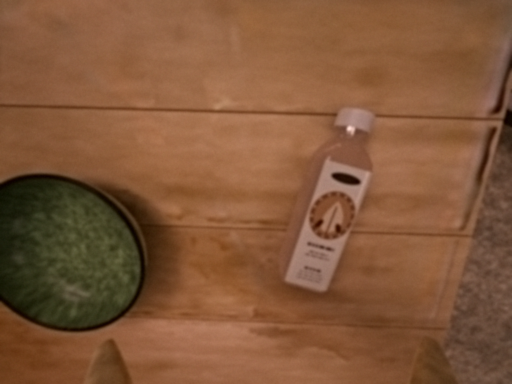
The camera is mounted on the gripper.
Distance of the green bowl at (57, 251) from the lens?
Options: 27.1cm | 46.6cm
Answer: 27.1cm
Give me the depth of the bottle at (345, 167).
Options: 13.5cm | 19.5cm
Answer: 19.5cm
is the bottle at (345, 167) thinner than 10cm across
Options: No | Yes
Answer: Yes
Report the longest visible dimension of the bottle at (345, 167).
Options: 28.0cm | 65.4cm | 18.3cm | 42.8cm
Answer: 18.3cm
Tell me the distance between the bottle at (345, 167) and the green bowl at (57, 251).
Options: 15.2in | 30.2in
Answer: 15.2in
